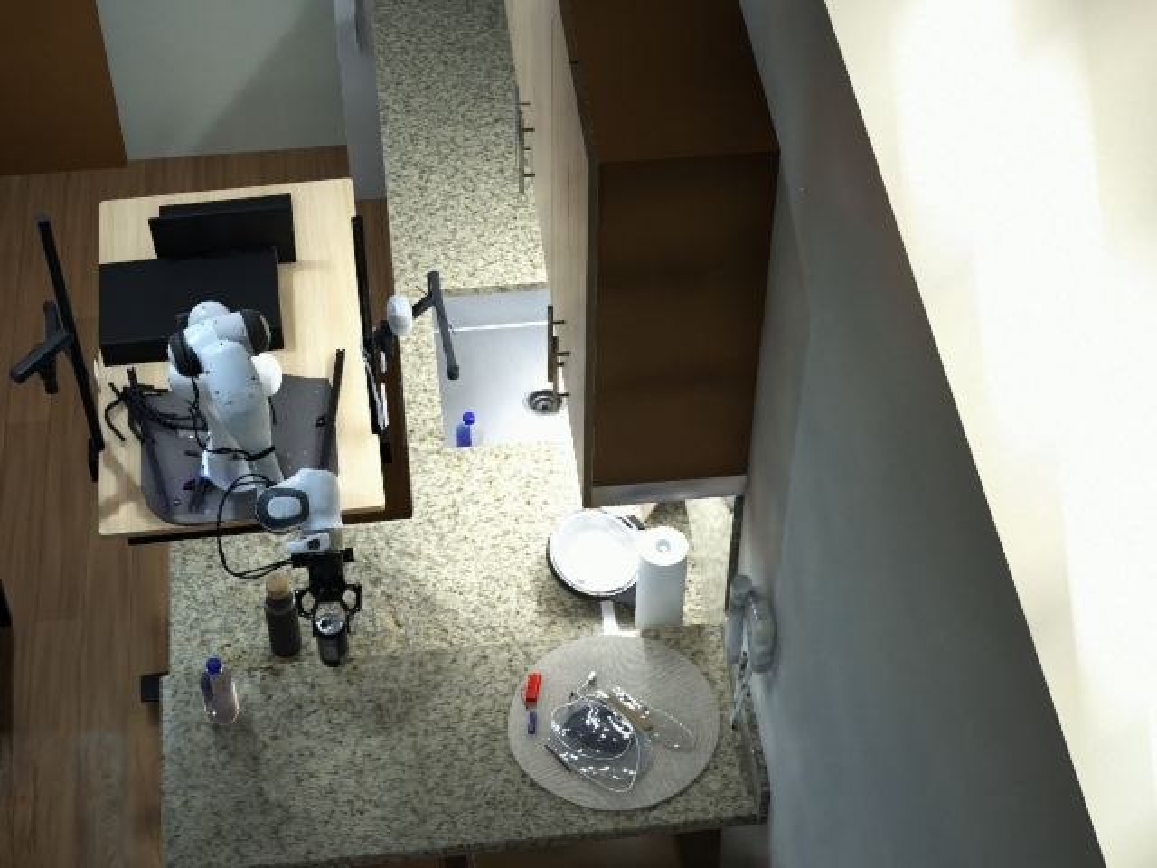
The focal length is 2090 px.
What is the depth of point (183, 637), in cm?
471.2
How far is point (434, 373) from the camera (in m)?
5.273
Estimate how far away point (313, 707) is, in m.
4.447
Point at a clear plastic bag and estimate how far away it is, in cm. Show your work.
Location: (583, 724)
Edge pixels: (560, 714), (641, 770)
Apparent span = sqrt((641 - 560)^2 + (770 - 714)^2) = 98 px
Actual span: about 21.4 cm
Distance from the camera = focal length * actual span / apparent span = 2090 * 21.4 / 98 = 456.4 cm
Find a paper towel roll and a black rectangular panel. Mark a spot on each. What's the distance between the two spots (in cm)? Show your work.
Paper towel roll: pixel (655, 579), depth: about 453.9 cm
Black rectangular panel: pixel (210, 226), depth: about 541.2 cm
Offset in the image plane: about 140.5 cm
Depth offset = 541.2 - 453.9 = 87.3 cm
Total distance = sqrt(offset in the image plane^2 + depth offset^2) = sqrt(140.5^2 + 87.3^2) = 165.4 cm
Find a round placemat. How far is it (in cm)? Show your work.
Location: (698, 713)
Edge pixels: (508, 723), (719, 723)
Apparent span = 719 - 508 = 211 px
Actual span: about 44.5 cm
Distance from the camera = focal length * actual span / apparent span = 2090 * 44.5 / 211 = 440.8 cm
